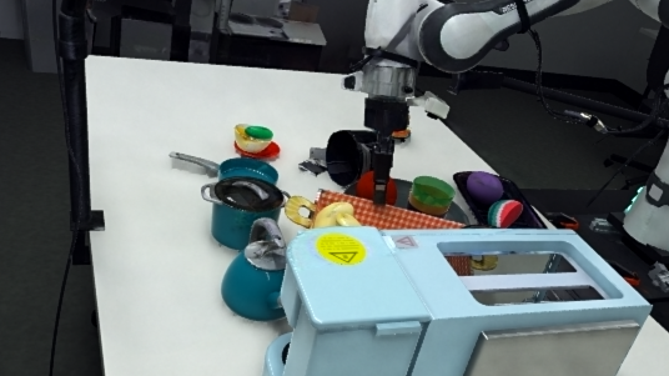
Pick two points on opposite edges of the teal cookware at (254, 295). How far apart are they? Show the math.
True span ≈ 7.6 cm
Opposite edges: (245, 318), (267, 269)
Span in the image = √((267 − 245)² + (318 − 269)²) = 54 px
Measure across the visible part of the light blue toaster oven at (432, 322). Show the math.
True span ≈ 48.0 cm
Opposite edges: (267, 348), (637, 292)
Span in the image = √((637 − 267)² + (348 − 292)²) = 374 px
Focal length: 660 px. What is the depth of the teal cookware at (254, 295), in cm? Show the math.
Distance = focal length × true span / span in the image = 660 × 7.6 / 54 = 92.9 cm
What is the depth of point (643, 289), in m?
1.349
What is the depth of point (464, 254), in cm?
87.8
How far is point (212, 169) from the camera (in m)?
1.252
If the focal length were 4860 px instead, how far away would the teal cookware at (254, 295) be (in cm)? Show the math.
Distance = focal length × true span / span in the image = 4860 × 7.6 / 54 = 684.0 cm
